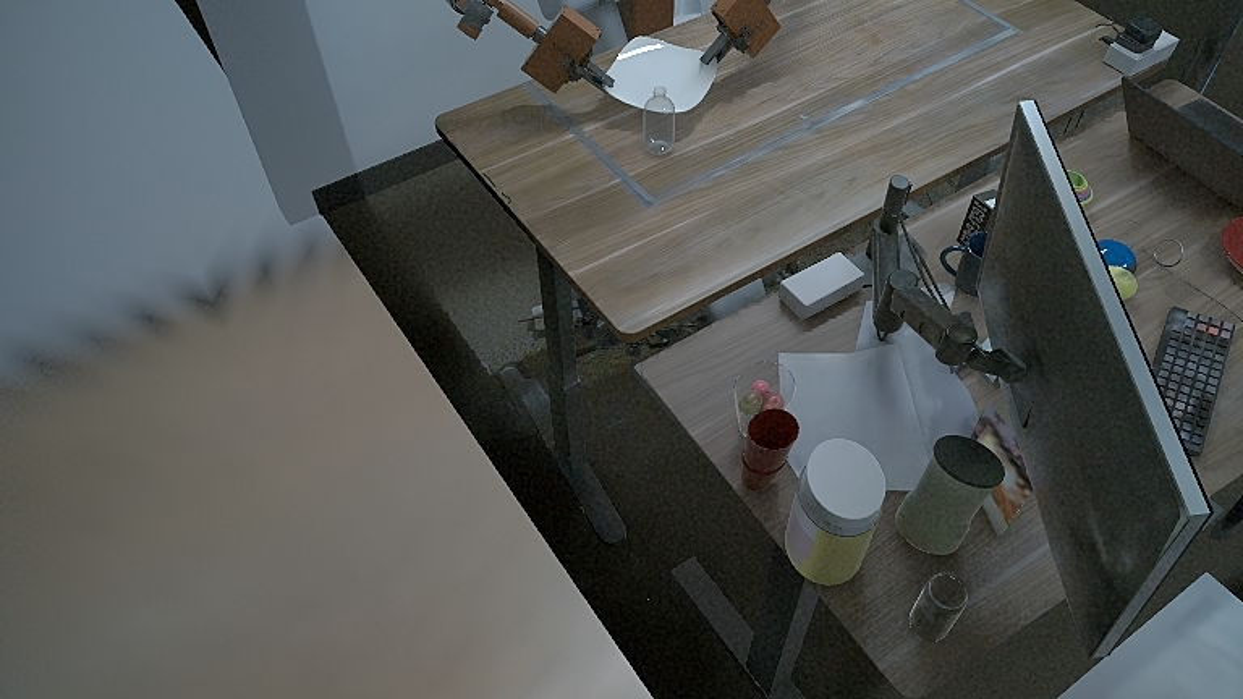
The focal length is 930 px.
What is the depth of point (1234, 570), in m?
2.224
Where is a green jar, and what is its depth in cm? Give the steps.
Location: (960, 487)
Edges: (921, 476), (975, 513)
Size in the image = √((975 - 921)² + (513 - 476)²) = 65 px
True size ≈ 8.5 cm
Depth = focal length · true size / size in the image = 930 · 8.5 / 65 = 121.6 cm
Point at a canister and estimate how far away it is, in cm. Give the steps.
Location: (816, 531)
Edges: (793, 501), (876, 523)
Size in the image = √((876 - 793)² + (523 - 501)²) = 86 px
True size ≈ 11.3 cm
Depth = focal length · true size / size in the image = 930 · 11.3 / 86 = 122.2 cm
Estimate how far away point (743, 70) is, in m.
2.063
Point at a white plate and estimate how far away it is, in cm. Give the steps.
Location: (687, 89)
Edges: (613, 64), (708, 90)
Size in the image = √((708 - 613)² + (90 - 64)²) = 98 px
True size ≈ 21.6 cm
Depth = focal length · true size / size in the image = 930 · 21.6 / 98 = 205.0 cm
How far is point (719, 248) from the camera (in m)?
1.708
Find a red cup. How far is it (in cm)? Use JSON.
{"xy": [763, 465], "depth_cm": 137.5}
